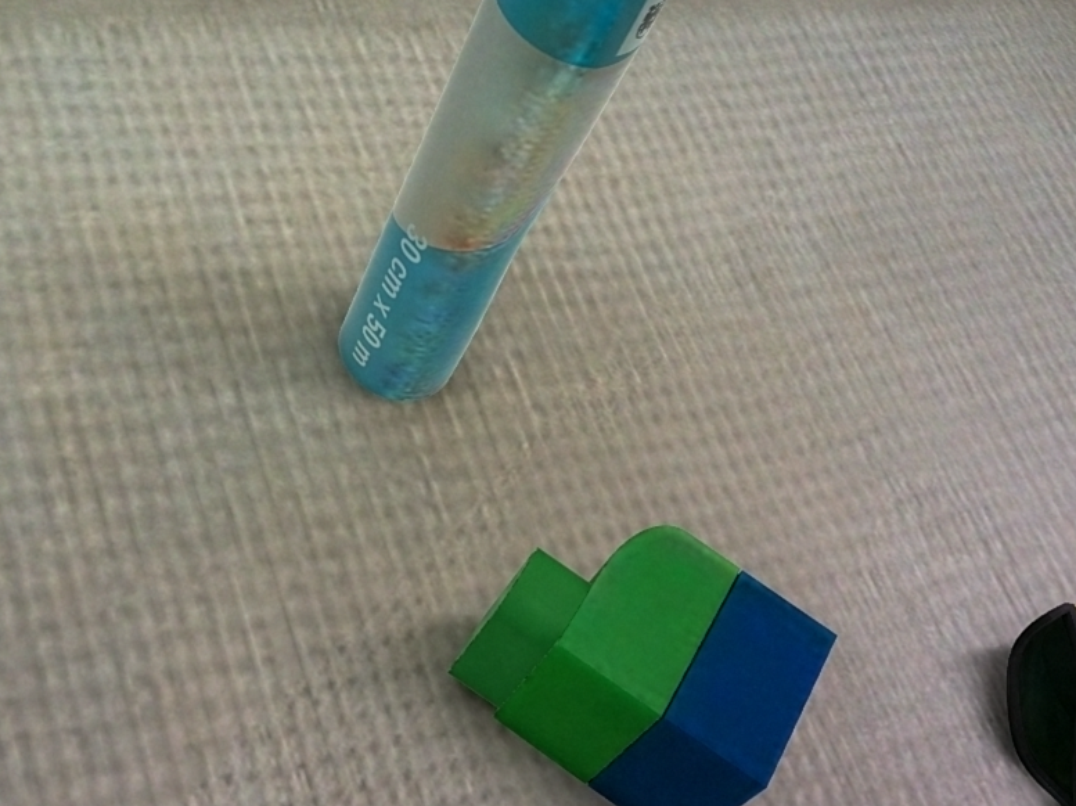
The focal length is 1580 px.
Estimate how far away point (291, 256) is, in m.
0.599
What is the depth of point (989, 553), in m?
0.636
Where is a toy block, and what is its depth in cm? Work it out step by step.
Location: (748, 648)
Edges: (677, 685), (779, 758)
Span in pixels = sqrt((779 - 677)^2 + (758 - 685)^2) = 125 px
Physical span ≈ 3.8 cm
Distance = focal length * physical span / span in pixels = 1580 * 3.8 / 125 = 48.0 cm
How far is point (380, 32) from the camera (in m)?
0.679
